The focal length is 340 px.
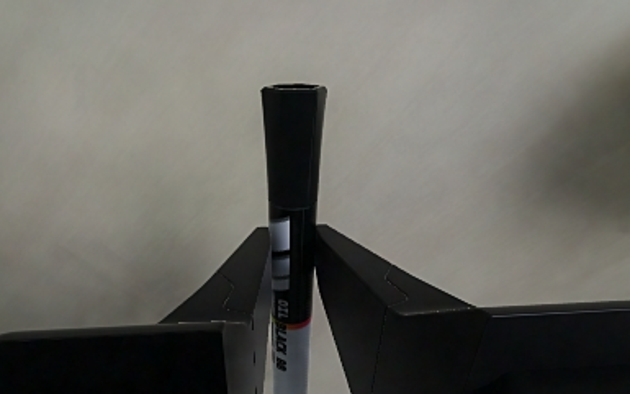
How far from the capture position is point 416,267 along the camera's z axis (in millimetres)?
182

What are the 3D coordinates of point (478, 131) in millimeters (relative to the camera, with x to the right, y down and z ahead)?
(69, -27, 156)

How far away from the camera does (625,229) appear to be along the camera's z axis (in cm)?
17.6

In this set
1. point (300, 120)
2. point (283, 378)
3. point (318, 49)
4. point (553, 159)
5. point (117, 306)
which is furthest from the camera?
point (117, 306)

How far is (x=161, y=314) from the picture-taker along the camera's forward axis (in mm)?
192

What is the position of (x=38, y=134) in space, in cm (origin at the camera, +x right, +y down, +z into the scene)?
(-13.1, -2.9, 15.0)

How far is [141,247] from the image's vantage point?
174 mm

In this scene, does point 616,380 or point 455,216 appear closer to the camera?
point 616,380

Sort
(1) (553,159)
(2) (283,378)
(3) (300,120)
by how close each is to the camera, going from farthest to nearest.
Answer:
(1) (553,159) > (2) (283,378) > (3) (300,120)

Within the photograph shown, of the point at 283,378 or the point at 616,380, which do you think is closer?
the point at 616,380

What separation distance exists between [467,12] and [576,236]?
0.384 feet

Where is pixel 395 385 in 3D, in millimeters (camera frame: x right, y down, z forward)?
(14, 33, 61)

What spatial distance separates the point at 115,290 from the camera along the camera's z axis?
18.5cm

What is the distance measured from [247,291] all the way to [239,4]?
0.384 ft

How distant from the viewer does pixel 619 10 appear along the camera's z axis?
140 millimetres

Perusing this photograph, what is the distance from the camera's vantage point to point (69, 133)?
0.150 m

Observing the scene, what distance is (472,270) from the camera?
18.3 cm

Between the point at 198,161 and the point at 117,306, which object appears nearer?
the point at 198,161

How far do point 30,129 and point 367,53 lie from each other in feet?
0.513

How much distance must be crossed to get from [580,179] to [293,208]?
0.142m

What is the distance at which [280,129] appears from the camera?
8.5 cm

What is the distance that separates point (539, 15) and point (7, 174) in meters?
0.243

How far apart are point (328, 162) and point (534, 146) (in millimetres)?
88
